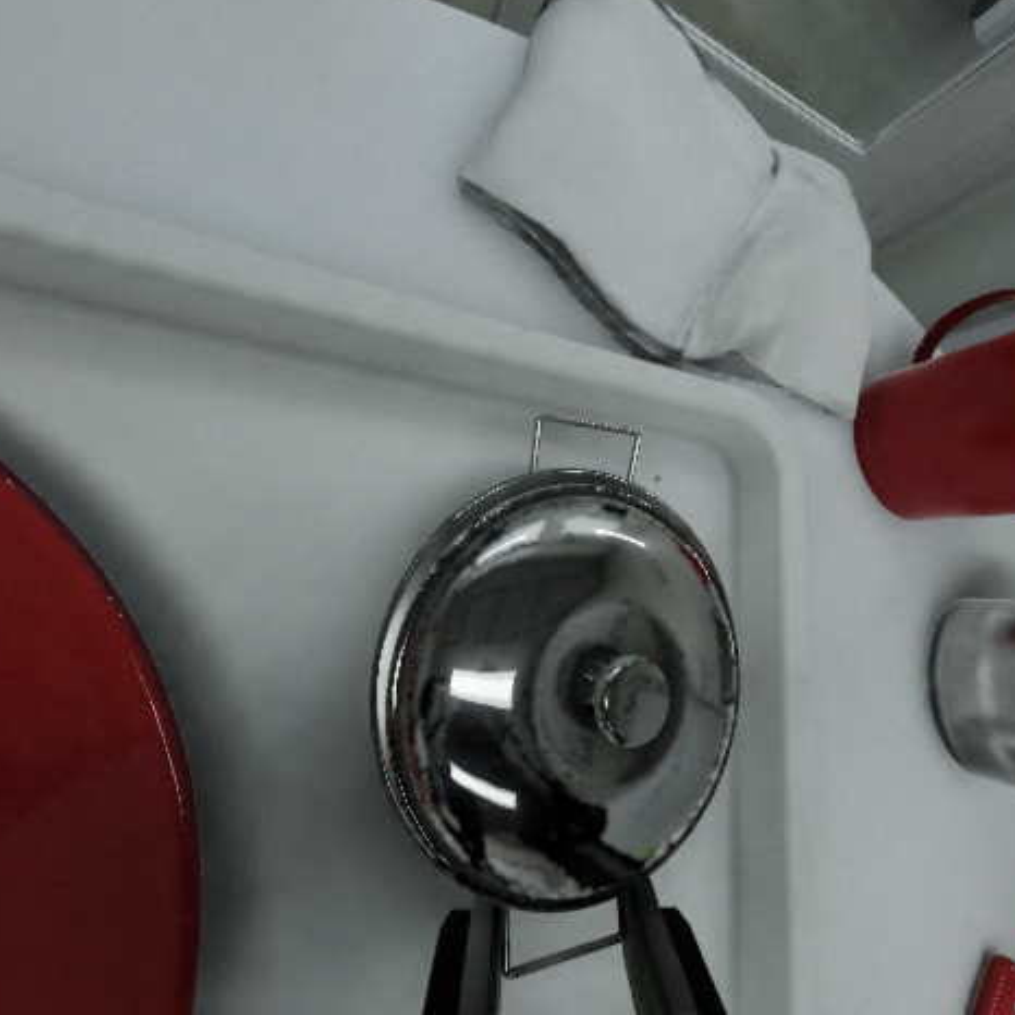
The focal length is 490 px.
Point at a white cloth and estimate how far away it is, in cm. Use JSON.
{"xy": [772, 306], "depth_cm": 19.9}
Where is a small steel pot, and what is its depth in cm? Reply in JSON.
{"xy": [563, 478], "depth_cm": 12.2}
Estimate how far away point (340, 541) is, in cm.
13.8
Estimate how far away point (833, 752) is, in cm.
21.4
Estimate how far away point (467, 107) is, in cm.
18.7
